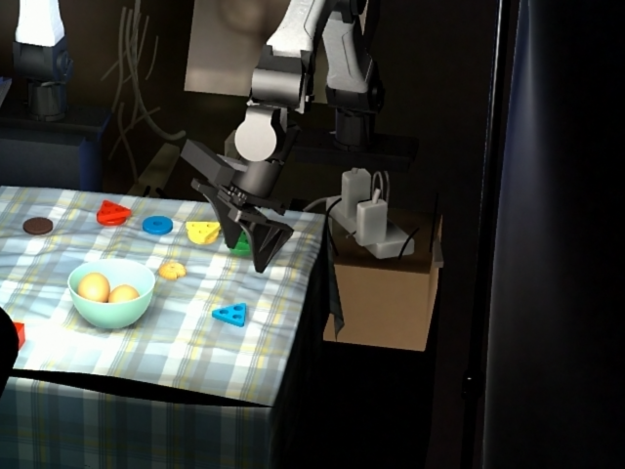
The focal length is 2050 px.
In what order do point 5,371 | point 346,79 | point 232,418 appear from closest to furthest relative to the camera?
1. point 5,371
2. point 232,418
3. point 346,79

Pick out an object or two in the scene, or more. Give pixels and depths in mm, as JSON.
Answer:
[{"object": "dark brown cookie", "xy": [39, 226], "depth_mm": 3011}, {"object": "red triangle", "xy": [115, 210], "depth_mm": 3036}, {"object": "yellow triangle", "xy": [199, 228], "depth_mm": 2998}, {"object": "blue disc", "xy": [155, 225], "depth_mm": 3020}, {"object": "blue triangle", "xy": [234, 310], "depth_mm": 2822}]

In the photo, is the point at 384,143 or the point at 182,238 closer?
the point at 182,238

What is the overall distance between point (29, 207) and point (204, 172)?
0.458 meters

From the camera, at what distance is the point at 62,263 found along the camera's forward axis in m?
2.934

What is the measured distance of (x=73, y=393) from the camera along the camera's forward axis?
2.662 metres

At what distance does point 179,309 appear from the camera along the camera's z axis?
2.833 m

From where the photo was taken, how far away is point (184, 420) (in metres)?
2.661

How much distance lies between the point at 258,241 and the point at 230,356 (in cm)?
16.1

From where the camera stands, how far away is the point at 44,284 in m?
2.880

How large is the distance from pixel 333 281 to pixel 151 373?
51.8cm

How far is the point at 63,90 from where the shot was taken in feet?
10.776

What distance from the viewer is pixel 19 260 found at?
2.935m

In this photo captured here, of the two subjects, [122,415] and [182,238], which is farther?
[182,238]

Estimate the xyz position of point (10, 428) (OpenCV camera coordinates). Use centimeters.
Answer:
(-39.8, 25.6, 270.4)

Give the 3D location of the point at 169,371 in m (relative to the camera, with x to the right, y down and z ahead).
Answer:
(-0.188, 0.181, 2.702)

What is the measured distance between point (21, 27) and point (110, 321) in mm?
643

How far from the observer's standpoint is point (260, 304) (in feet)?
9.356
